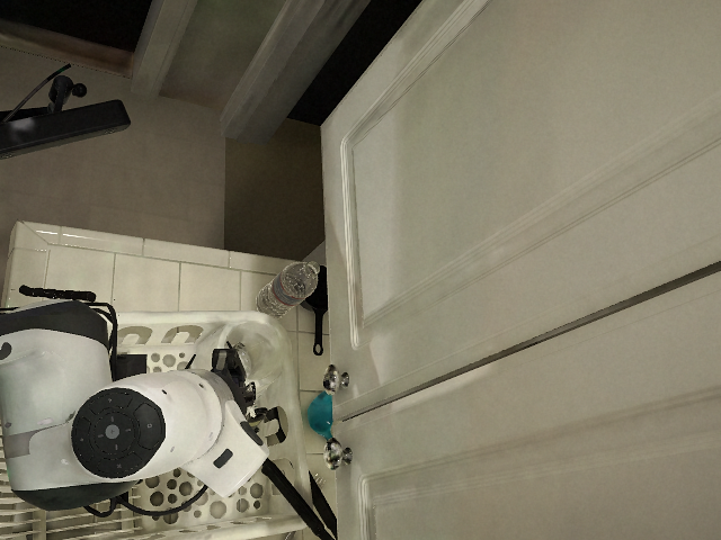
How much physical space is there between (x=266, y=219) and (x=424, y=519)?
76.12 inches

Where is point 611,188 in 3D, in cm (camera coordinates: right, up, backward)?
(16.0, 5.2, -43.9)

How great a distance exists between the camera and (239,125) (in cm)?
240.3

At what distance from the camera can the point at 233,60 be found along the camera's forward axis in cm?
224.7

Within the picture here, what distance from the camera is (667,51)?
16.14 inches

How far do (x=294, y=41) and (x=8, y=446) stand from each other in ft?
5.449

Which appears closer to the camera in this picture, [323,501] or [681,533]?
[681,533]

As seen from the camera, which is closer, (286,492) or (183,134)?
(286,492)

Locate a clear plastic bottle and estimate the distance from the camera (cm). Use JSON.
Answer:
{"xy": [290, 278], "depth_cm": 112.9}

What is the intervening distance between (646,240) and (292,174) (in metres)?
2.205

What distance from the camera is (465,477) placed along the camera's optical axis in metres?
0.530

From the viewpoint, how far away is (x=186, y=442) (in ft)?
1.889

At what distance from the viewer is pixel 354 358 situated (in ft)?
2.329

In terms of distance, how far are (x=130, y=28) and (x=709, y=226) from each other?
244.1 centimetres

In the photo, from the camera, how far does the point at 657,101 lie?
41.2 cm

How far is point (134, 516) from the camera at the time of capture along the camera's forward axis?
1.024 meters

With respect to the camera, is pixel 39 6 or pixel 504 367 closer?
pixel 504 367

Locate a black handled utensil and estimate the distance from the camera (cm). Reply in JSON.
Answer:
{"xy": [270, 467], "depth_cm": 105.9}

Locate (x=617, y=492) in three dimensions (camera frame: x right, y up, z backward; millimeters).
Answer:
(149, -129, -399)
